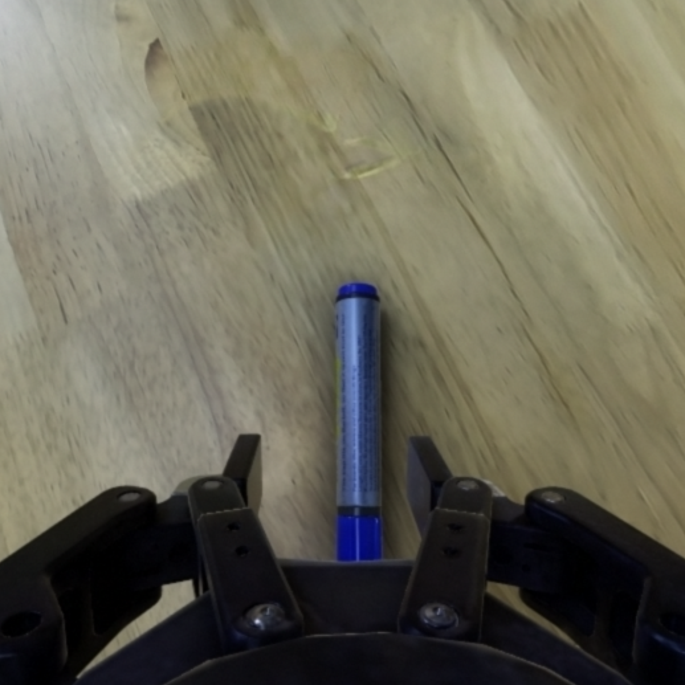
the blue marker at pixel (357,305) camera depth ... 231 mm
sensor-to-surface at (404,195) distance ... 265 mm
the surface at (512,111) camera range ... 276 mm
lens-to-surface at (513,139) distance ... 273 mm
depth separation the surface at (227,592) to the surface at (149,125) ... 186 mm
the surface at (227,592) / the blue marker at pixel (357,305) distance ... 155 mm
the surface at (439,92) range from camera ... 279 mm
